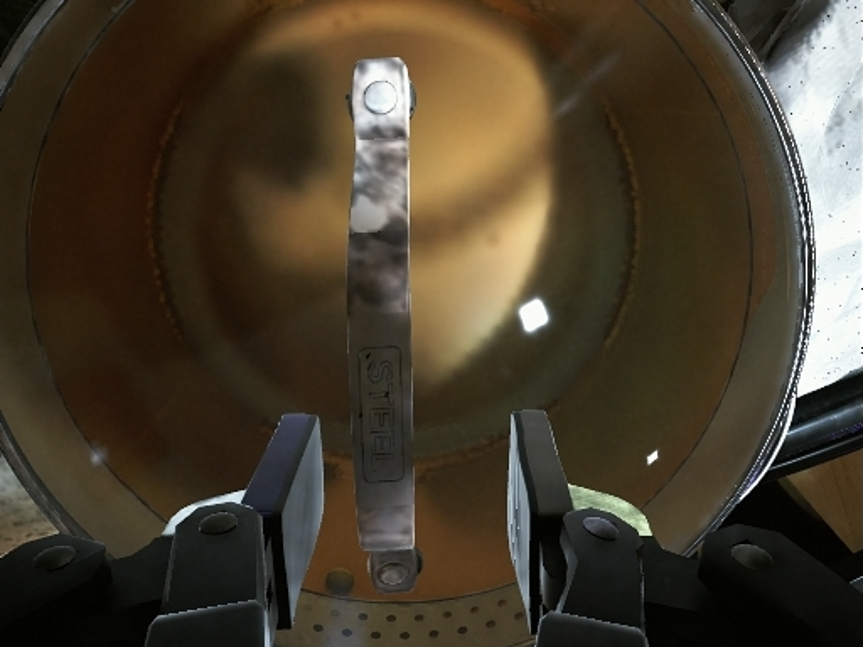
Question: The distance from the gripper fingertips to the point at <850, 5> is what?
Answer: roughly 20.0 cm

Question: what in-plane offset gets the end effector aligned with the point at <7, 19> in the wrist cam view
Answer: left by 17.7 cm, then up by 10.2 cm

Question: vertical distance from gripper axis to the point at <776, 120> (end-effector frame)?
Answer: up by 6.4 cm

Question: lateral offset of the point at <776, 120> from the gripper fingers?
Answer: right by 8.7 cm

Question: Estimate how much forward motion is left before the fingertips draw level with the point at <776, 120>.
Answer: roughly 4.8 cm

